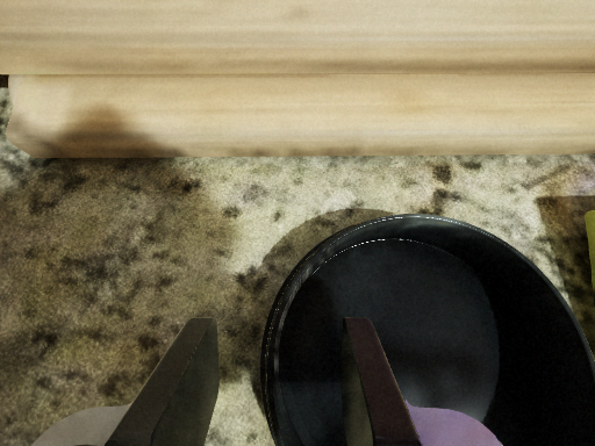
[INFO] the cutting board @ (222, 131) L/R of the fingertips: left
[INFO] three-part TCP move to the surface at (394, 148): 4.4 centimeters right, 5.4 centimeters up and 5.9 centimeters forward
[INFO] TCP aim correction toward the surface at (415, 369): 4.5 centimeters right and 2.2 centimeters down
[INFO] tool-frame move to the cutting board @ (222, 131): 2.5 centimeters left, 6.0 centimeters up and 5.2 centimeters forward
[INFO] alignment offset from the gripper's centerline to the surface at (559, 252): 10.7 centimeters right and 1.3 centimeters up
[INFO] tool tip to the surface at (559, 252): 11.8 centimeters
